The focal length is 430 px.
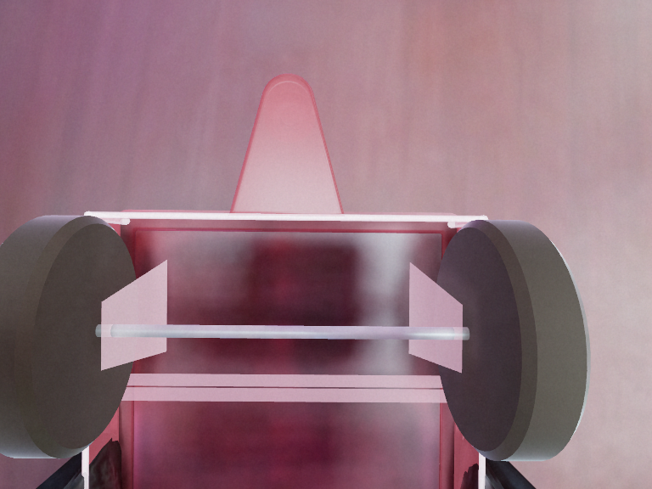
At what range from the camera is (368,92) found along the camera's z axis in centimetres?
24.0

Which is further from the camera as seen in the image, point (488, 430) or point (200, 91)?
point (200, 91)

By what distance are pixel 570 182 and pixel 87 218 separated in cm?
25.4

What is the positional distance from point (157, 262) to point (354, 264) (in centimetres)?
4.3

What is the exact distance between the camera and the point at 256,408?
93 millimetres

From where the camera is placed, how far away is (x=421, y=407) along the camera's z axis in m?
0.095

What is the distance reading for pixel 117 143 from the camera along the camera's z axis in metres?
0.217

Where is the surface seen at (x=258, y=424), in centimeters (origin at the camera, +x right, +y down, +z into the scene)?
(-1.5, 3.9, 9.3)

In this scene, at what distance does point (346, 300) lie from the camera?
0.309ft

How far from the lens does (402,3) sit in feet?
0.821

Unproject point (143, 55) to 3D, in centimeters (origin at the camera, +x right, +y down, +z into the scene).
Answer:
(-9.8, -10.2, 22.6)

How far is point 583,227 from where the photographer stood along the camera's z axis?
0.245 m

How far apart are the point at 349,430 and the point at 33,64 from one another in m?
0.242

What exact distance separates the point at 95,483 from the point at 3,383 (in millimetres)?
43

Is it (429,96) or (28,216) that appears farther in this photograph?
(429,96)

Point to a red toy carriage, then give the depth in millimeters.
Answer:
(185, 374), 91 millimeters

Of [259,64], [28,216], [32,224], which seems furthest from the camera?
[259,64]

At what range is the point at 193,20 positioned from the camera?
232 mm
